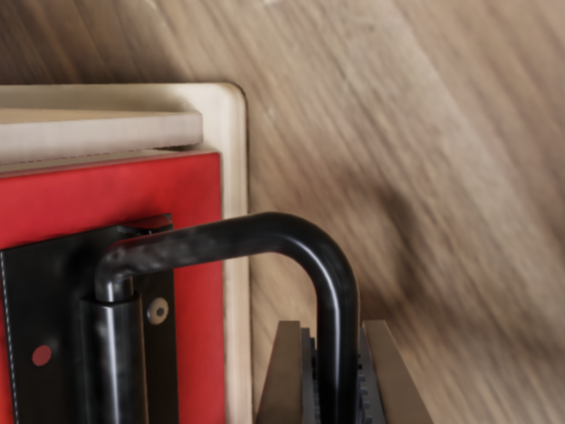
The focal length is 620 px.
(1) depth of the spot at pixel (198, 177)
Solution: 0.166 metres
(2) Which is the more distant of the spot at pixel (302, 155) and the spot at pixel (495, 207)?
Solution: The spot at pixel (302, 155)
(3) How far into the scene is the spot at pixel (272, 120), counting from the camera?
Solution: 0.174 metres
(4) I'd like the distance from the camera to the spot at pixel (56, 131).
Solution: 0.138 metres
